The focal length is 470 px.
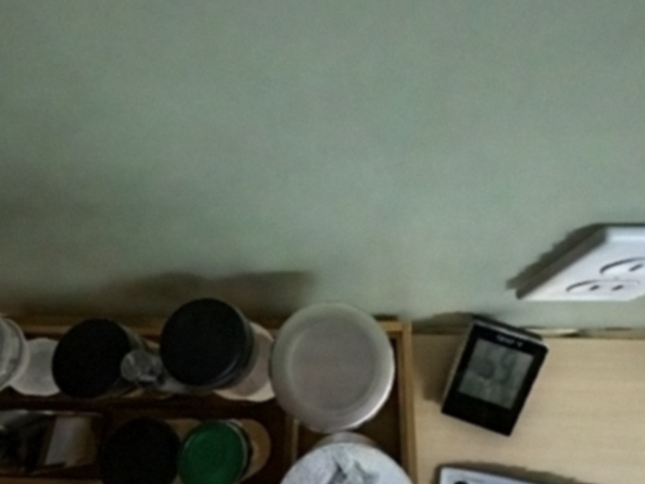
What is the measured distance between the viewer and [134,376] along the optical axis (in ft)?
0.923

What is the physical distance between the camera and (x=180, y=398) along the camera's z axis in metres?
0.419

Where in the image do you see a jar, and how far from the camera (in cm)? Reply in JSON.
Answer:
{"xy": [32, 362], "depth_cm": 37.9}

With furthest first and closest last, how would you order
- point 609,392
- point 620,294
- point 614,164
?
point 609,392
point 620,294
point 614,164

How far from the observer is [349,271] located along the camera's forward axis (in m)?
0.283

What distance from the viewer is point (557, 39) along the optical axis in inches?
3.99

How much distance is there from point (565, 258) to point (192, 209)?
18.0cm

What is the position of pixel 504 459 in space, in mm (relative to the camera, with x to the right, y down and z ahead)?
(153, 181, 399)

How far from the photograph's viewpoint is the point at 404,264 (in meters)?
0.266

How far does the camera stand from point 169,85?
4.77 inches

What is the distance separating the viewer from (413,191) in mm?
176

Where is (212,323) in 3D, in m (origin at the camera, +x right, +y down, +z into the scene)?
(-0.061, 0.045, 0.260)

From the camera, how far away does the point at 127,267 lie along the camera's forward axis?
0.943 ft

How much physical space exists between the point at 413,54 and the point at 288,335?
6.68 inches

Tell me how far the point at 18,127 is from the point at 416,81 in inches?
4.74

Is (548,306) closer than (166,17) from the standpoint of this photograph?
No

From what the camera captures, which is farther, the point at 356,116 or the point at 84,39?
the point at 356,116

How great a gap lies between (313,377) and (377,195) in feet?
0.346
